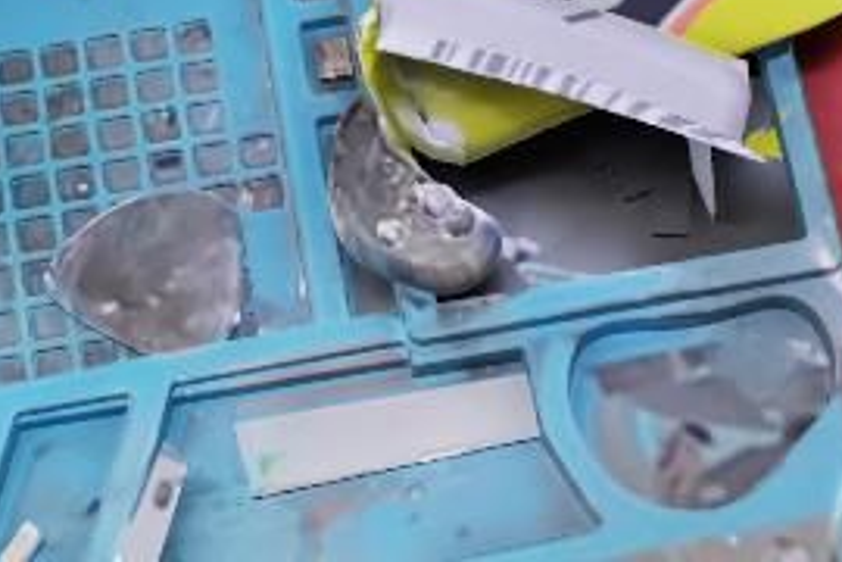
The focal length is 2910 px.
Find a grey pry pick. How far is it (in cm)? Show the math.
Pixel: (129, 288)
Edges: (47, 271), (242, 271)
Apparent size = 242 - 47 = 195 px
Real size: about 3.3 cm
Depth = focal length * real size / apparent size = 2910 * 3.3 / 195 = 49.2 cm
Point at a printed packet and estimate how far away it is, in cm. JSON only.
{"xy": [643, 60], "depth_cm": 48.0}
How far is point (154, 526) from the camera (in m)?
0.463
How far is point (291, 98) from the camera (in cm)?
50.0
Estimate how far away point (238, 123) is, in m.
0.501
